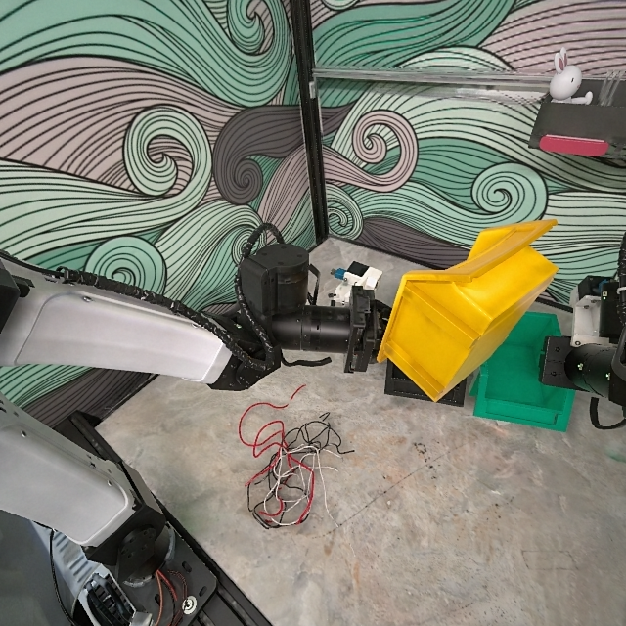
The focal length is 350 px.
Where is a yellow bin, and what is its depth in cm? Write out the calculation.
Location: (423, 341)
Endpoints: (403, 371), (521, 222)
Apparent span = √((521 - 403)² + (371 - 222)²) = 190 px
Actual span ≈ 17.9 cm
Distance from the camera = focal length × actual span / apparent span = 350 × 17.9 / 190 = 33.0 cm
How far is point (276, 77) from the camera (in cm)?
71.7
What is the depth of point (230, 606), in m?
0.415
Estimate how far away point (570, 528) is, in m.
0.433
